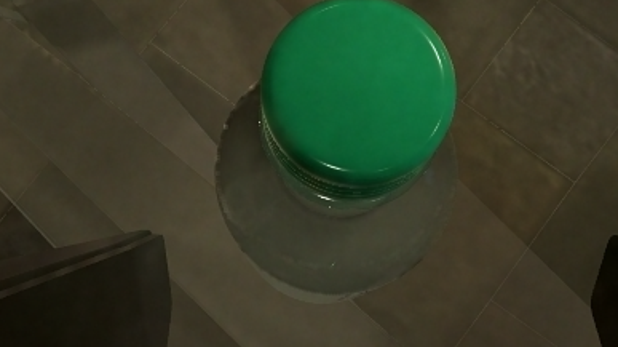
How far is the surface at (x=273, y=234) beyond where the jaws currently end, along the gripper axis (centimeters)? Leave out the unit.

5.1

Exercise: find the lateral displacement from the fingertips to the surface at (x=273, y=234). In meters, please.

left: 0.014

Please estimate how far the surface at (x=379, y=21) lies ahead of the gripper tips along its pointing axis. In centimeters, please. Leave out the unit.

3.3

